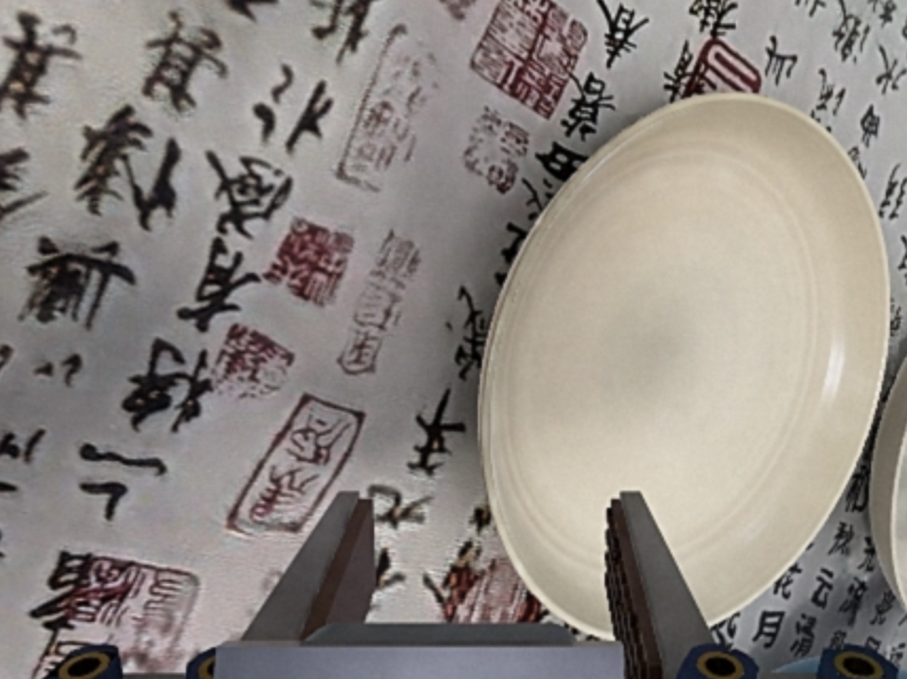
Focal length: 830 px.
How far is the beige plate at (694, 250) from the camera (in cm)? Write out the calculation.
Real size ~ 19.3 cm
Opposite edges: (594, 634), (773, 97)
Size in the image = sqrt((773 - 594)**2 + (634 - 97)**2) = 566 px
Depth = focal length * real size / size in the image = 830 * 19.3 / 566 = 28.3 cm
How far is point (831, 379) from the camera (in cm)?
35.0
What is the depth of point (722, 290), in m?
0.317
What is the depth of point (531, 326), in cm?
26.9
